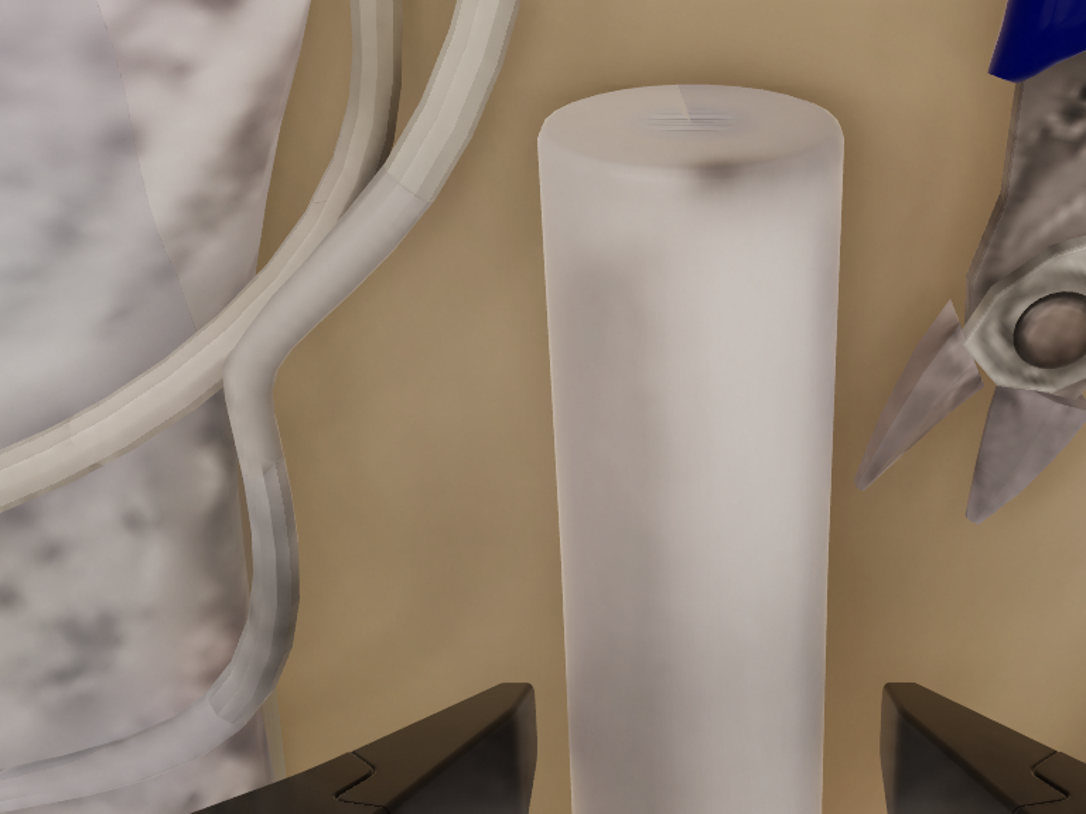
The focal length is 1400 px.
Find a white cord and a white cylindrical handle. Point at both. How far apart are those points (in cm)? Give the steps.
White cord: at (349, 238), depth ≈ 13.8 cm
White cylindrical handle: at (680, 650), depth ≈ 14.6 cm
Offset across the image ≈ 5.3 cm
Depth offset = 14.6 − 13.8 = 0.8 cm
Straight-line distance = √(offset across the image² + depth offset²) = √(5.3² + 0.8²) = 5.4 cm
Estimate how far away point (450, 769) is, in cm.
13.1
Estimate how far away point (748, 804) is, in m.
0.16
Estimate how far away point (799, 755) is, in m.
0.16
